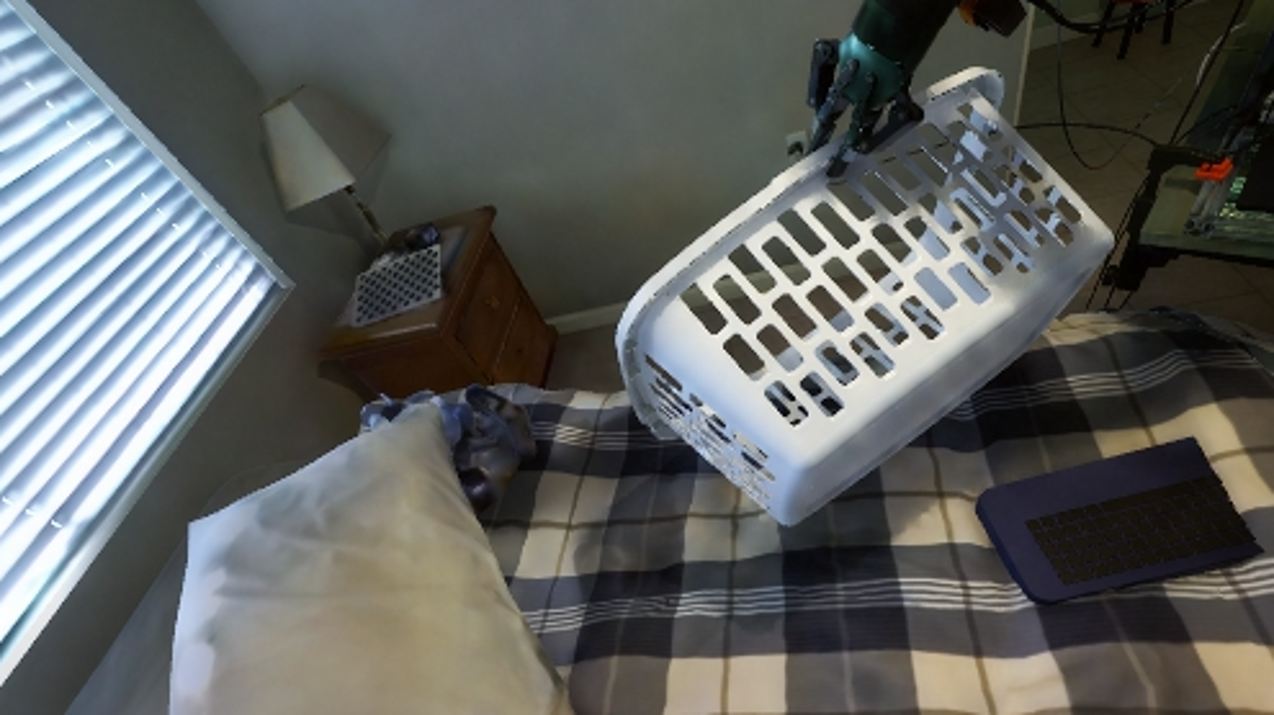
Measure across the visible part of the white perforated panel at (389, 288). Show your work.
Physical size: about 29.1 cm
Edge pixels: (355, 301), (439, 270)
Size in the image = sqrt((439 - 355)^2 + (301 - 270)^2) = 90 px
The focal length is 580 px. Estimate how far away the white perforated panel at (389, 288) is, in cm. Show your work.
Depth = focal length * physical size / size in the image = 580 * 29.1 / 90 = 187.5 cm
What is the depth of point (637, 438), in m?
1.095
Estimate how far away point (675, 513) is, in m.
0.958
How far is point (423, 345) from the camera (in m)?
1.751
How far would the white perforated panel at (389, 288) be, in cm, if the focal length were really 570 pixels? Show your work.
Depth = focal length * physical size / size in the image = 570 * 29.1 / 90 = 184.3 cm
